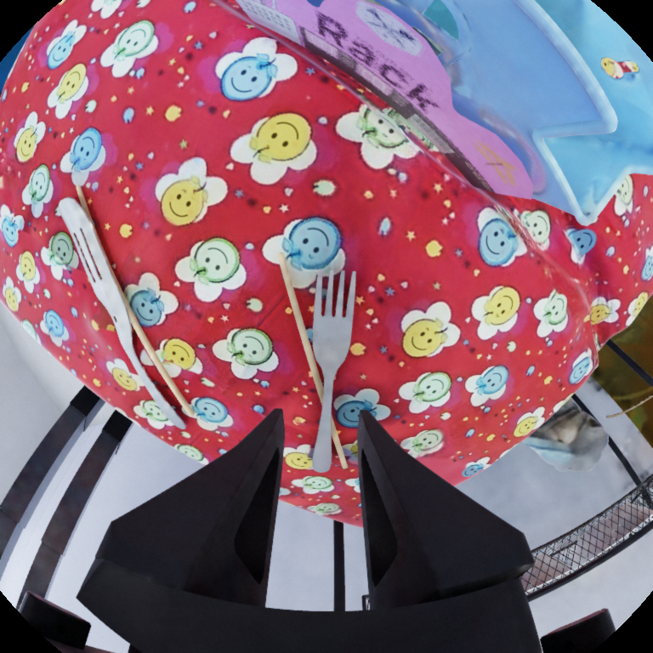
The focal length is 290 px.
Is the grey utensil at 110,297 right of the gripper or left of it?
left
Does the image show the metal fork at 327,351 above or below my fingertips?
above
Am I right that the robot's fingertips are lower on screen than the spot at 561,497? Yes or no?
no
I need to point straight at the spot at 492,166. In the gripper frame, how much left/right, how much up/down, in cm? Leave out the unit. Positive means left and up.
-6.9, 9.8
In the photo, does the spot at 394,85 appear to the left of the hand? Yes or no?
no
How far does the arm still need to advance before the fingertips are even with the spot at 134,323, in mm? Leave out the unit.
69
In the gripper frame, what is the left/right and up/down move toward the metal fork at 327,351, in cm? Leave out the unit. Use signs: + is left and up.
-0.2, -1.0
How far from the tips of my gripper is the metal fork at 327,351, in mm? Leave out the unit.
72
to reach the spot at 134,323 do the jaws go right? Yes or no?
no
